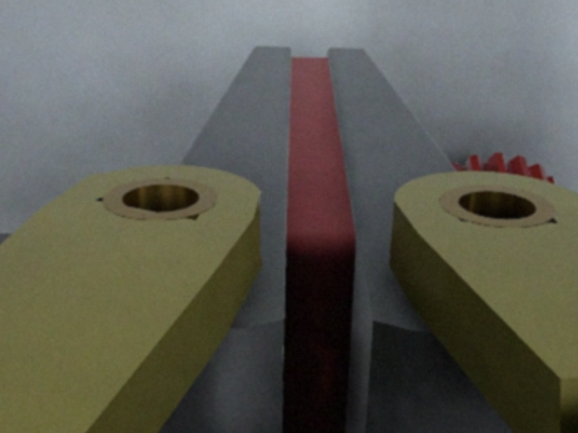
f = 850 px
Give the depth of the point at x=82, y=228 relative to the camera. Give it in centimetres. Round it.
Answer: approximately 4 centimetres
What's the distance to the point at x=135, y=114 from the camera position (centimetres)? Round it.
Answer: approximately 13 centimetres
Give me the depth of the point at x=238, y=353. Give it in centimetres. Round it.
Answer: approximately 4 centimetres
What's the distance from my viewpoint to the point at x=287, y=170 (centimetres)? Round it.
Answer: approximately 6 centimetres
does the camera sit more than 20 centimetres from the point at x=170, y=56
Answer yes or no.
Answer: no
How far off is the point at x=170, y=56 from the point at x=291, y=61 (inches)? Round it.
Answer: approximately 1 inch
